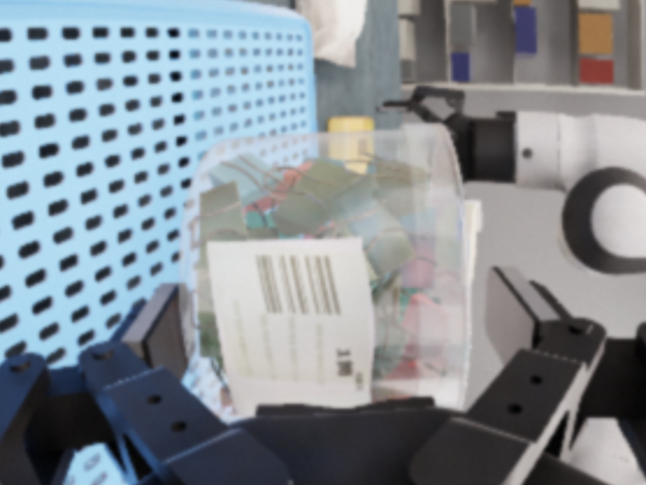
Prompt: Say whether the point at x=231, y=330 is located less than 20 centimeters from the camera that shot this.
Response: yes

Prompt: How far into the scene is the point at x=170, y=356, counting from the camera? Round it. Tell me briefly.
Response: 13 centimeters or so.

Prompt: Let me know the depth of the point at x=510, y=121. Round it. Tell me briefly.
Response: The point at x=510, y=121 sits about 55 centimeters away.

